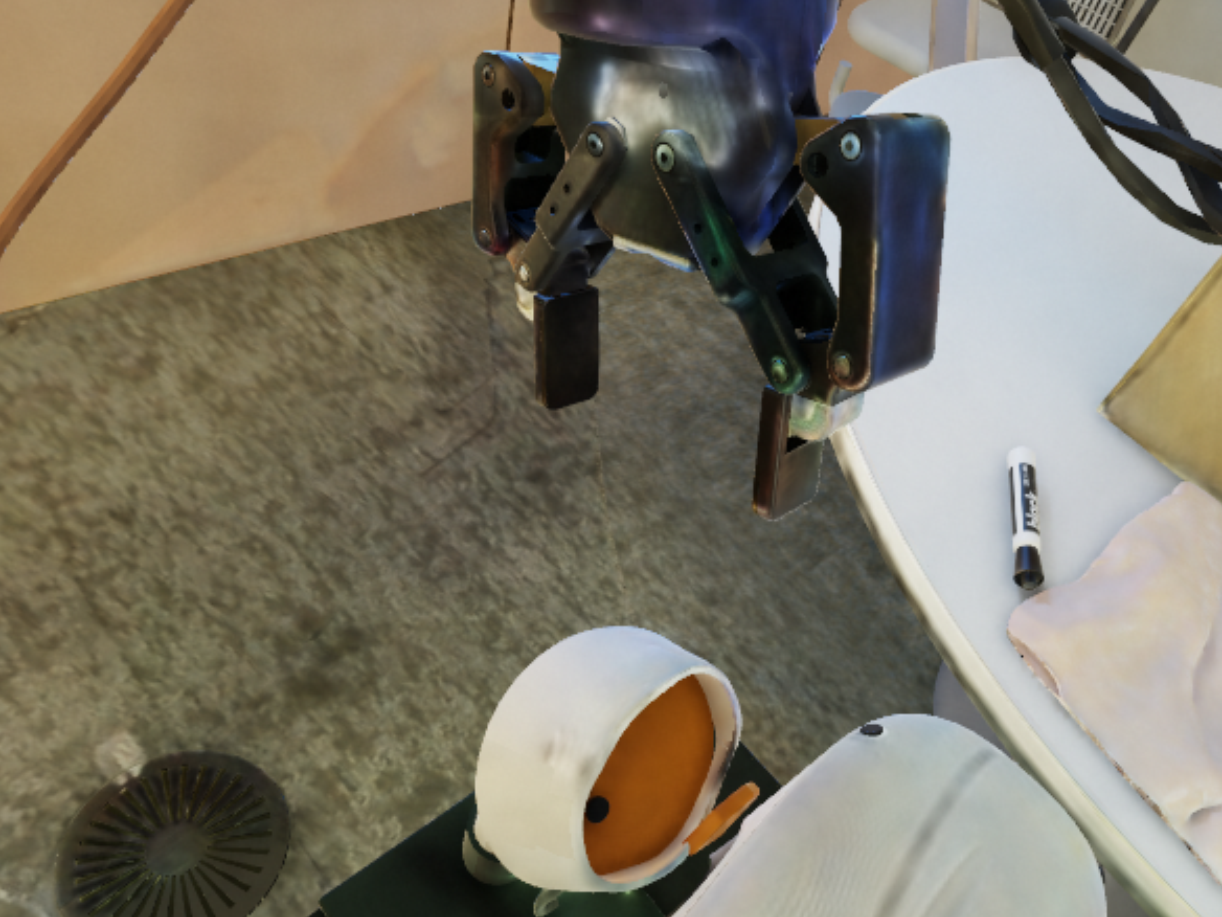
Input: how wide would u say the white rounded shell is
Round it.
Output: It's about 4 in across.
